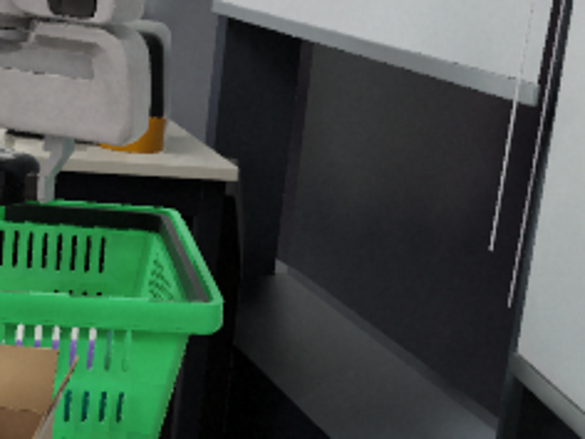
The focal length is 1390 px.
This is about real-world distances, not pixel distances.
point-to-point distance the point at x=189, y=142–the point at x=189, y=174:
0.8 ft
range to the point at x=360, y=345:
9.3 ft
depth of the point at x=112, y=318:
3.0 ft
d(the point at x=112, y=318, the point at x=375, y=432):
4.9 ft
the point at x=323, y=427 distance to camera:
7.7 ft
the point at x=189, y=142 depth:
8.1 ft
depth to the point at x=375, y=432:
7.7 ft
